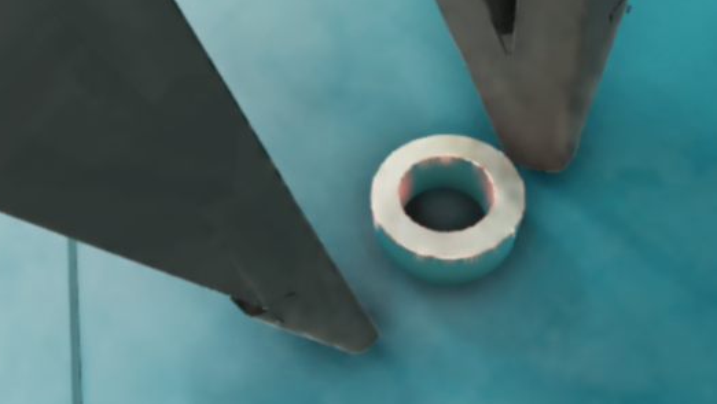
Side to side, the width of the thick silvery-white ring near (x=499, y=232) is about 24 mm.
